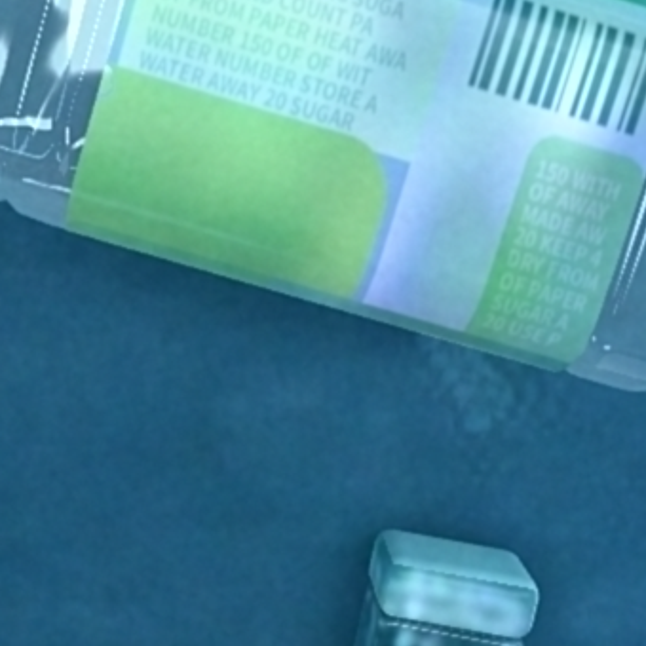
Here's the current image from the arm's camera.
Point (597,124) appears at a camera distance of fourteen centimetres.
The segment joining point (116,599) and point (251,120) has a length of eleven centimetres.
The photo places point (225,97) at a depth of thirteen centimetres.
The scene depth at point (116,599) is twenty centimetres.
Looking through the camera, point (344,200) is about fourteen centimetres away.
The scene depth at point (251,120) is fourteen centimetres.
